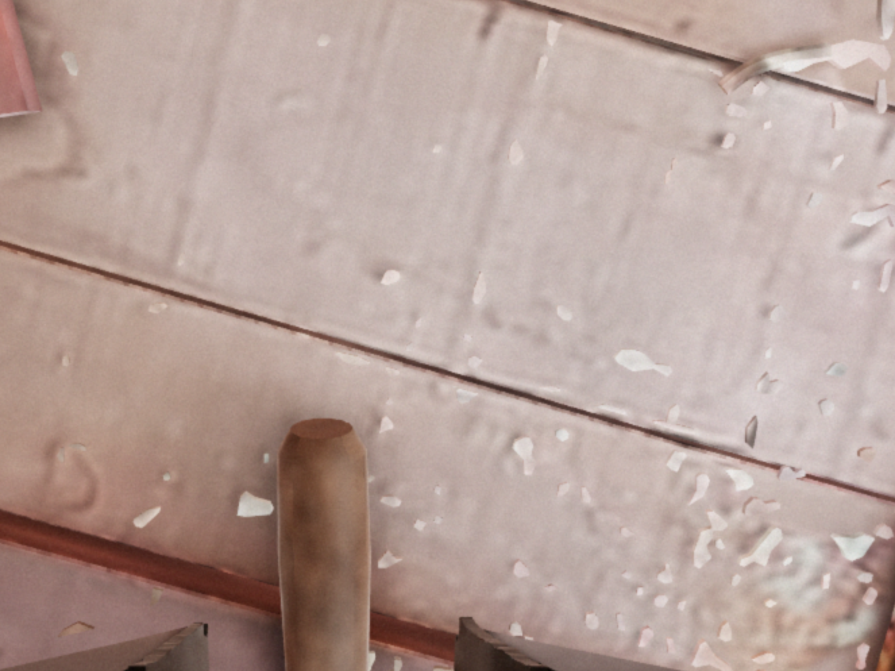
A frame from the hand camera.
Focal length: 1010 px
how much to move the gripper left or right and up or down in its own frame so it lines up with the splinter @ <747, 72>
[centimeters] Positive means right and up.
(9.5, 11.9)
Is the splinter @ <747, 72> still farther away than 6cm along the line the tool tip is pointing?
No.
